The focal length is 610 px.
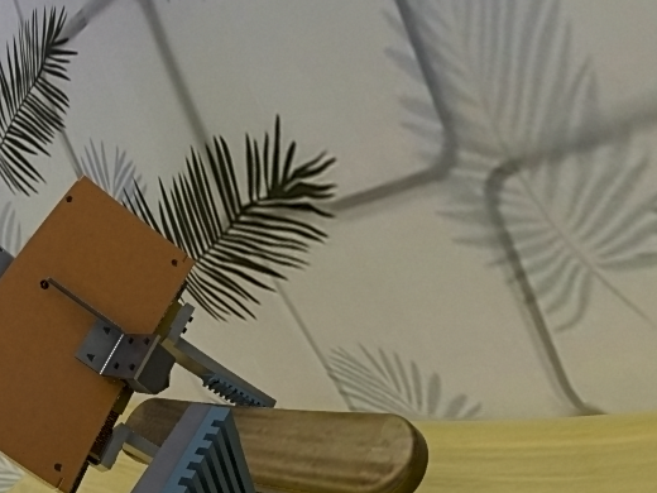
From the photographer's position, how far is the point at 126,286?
13.34 inches

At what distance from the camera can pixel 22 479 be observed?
629 mm

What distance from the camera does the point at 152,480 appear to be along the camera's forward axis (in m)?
0.099

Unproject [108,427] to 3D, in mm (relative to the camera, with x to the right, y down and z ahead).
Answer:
(-127, 101, 319)

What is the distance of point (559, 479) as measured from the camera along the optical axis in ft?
1.060

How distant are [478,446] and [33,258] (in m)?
0.297

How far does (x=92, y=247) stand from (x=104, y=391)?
80 millimetres

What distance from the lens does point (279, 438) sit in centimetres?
33.1

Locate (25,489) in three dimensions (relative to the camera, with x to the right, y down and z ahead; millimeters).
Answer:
(-353, 273, 602)

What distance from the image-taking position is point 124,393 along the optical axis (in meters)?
0.319

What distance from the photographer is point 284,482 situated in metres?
0.306

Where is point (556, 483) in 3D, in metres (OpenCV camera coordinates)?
(0.125, 0.143, 0.321)

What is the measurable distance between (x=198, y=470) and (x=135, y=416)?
36.3cm

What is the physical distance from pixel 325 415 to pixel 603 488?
0.159 meters

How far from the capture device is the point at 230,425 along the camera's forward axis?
0.116 m

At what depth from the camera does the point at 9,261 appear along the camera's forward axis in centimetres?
31.5
